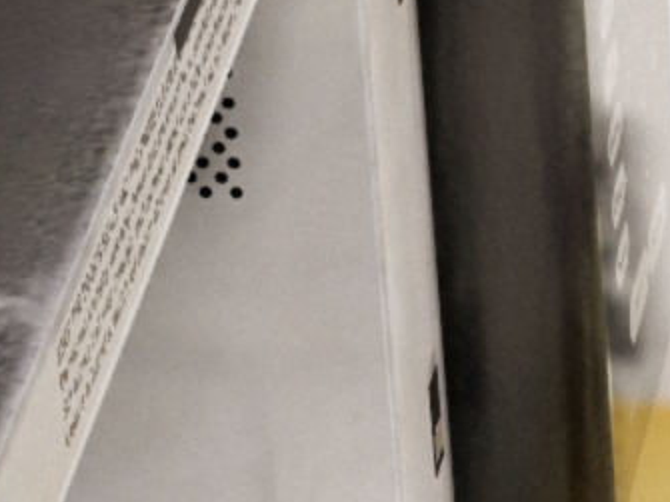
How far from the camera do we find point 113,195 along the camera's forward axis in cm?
109.8

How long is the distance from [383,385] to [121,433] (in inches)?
2.01

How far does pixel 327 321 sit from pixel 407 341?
0.066 ft

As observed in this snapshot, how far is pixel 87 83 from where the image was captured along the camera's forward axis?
112.2 cm

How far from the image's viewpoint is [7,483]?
103.3 centimetres

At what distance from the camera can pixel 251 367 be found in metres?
1.34

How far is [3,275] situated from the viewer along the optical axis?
107.1 centimetres

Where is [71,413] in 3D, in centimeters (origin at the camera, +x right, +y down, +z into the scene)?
(-3.8, 2.4, 107.2)

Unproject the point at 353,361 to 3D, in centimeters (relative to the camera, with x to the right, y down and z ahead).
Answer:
(0.3, 2.0, 134.1)

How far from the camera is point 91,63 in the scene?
3.700 ft

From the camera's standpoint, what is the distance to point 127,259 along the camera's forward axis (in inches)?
43.64

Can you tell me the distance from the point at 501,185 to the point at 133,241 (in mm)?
265

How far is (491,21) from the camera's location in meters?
1.35

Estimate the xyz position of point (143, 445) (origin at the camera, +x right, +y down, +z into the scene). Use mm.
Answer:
(-35, 36, 1357)

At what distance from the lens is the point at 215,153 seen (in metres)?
1.32
